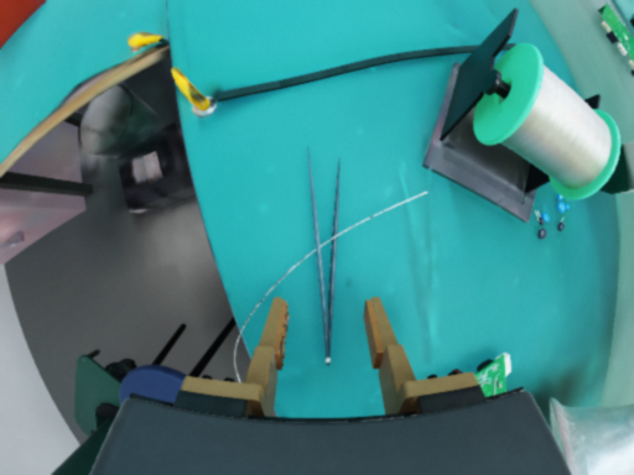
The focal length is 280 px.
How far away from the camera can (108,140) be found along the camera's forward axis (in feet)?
2.120

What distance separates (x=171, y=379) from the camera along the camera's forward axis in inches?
18.80

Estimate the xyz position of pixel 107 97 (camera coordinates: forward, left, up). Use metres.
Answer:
(0.640, 0.676, 0.453)

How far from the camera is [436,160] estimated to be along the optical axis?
15.8cm

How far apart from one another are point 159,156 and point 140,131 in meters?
0.145

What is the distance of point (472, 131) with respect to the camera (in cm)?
16.0

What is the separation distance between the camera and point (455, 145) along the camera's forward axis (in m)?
0.160

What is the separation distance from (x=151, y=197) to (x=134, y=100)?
32.0 cm

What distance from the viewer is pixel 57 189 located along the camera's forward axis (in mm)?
691

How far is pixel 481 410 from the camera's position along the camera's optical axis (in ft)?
0.200

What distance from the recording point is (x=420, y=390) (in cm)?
7.4

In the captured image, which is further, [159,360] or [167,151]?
[167,151]

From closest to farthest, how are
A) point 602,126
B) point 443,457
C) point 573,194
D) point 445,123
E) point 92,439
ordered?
1. point 443,457
2. point 602,126
3. point 573,194
4. point 445,123
5. point 92,439

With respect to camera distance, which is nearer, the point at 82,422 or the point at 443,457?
the point at 443,457

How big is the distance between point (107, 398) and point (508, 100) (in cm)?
122.9

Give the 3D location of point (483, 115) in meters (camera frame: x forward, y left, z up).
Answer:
(0.119, -0.087, 0.064)

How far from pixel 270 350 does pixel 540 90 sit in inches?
6.11
